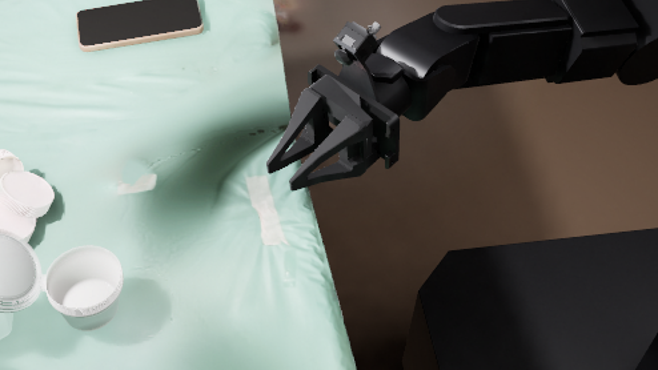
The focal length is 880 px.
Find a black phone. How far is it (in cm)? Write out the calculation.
Position in the image: (184, 17)
Endpoints: (77, 32), (200, 12)
Size in pixels = √((200 − 77)² + (32 − 12)²) = 125 px
Real size ≈ 15.7 cm
Depth = focal length × real size ÷ size in pixels = 880 × 15.7 ÷ 125 = 110.5 cm
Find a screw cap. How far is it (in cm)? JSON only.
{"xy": [27, 185], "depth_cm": 91.1}
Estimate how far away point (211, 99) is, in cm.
106.0
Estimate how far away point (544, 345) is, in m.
1.221
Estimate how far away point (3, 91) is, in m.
1.042
